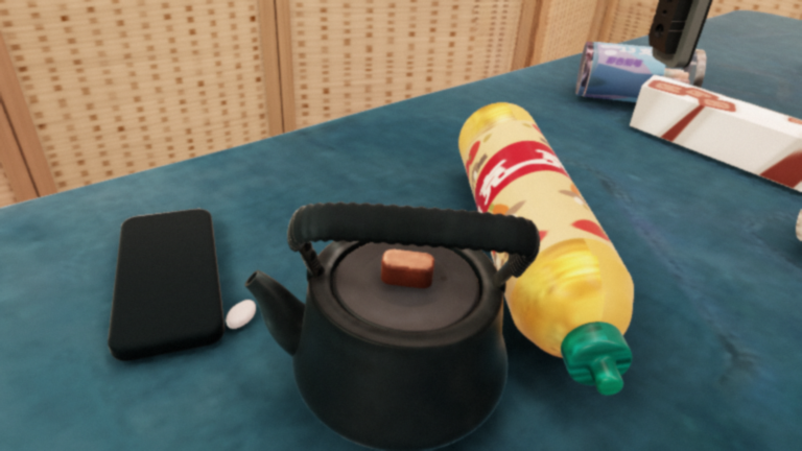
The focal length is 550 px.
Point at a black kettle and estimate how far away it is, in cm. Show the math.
Pixel: (449, 393)
Edges: (261, 314), (503, 337)
Span in the image = sqrt((503 - 261)^2 + (337 - 314)^2) = 243 px
Physical span: about 9.9 cm
Distance = focal length * physical span / span in the image = 550 * 9.9 / 243 = 22.4 cm
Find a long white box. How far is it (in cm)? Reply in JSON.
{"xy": [713, 132], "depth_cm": 47.0}
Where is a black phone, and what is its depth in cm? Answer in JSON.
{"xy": [151, 311], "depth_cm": 27.3}
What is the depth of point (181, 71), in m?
1.008
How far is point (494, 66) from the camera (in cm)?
127.2
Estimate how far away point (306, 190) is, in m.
0.397
